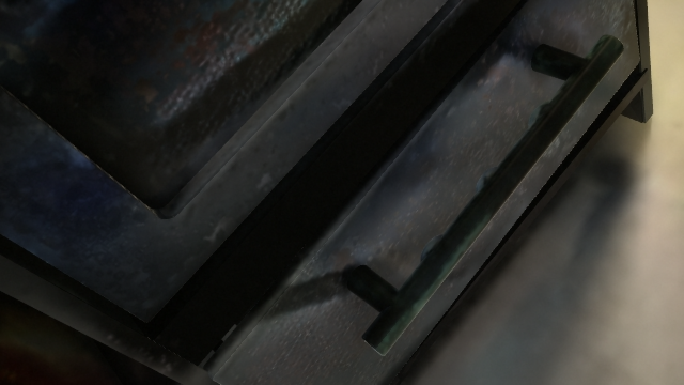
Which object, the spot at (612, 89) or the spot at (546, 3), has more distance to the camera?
spot at (612, 89)
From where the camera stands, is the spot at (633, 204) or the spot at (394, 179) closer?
spot at (394, 179)
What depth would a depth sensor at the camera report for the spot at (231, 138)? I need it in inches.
10.4
